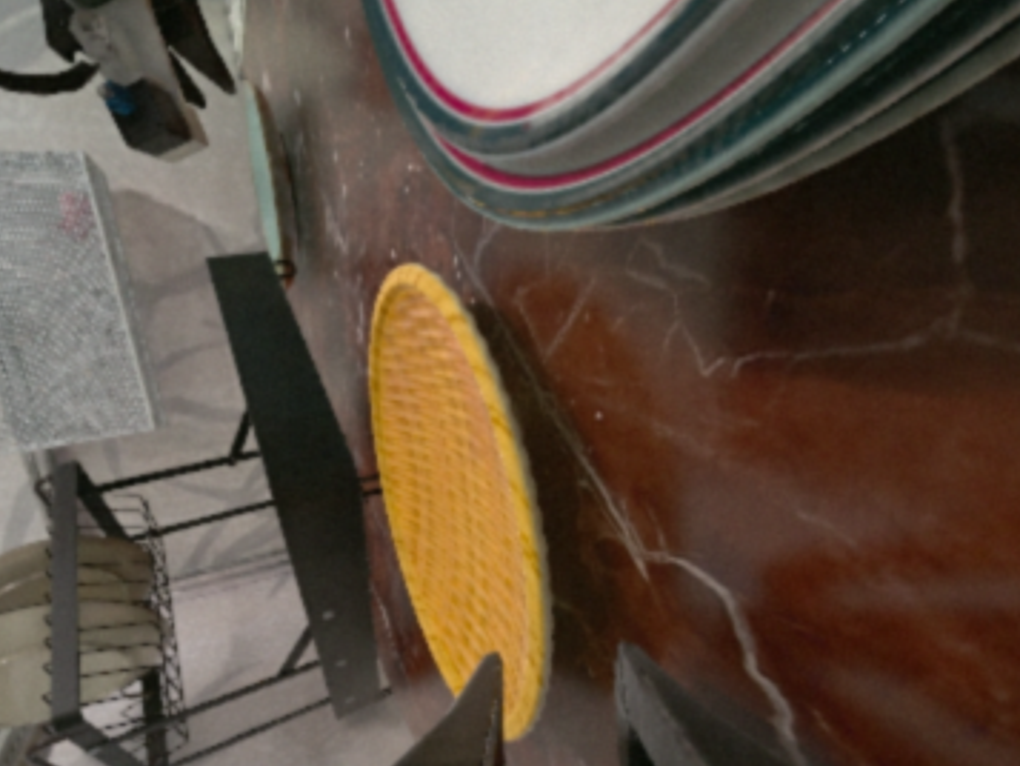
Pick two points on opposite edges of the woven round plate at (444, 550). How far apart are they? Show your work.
Actual size ≈ 15.6 cm
Opposite edges: (408, 263), (514, 739)
Size in pixels = sqrt((514 - 408)^2 + (739 - 263)^2) = 488 px
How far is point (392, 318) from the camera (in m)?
0.23
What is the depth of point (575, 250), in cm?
14.1
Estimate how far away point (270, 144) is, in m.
0.48
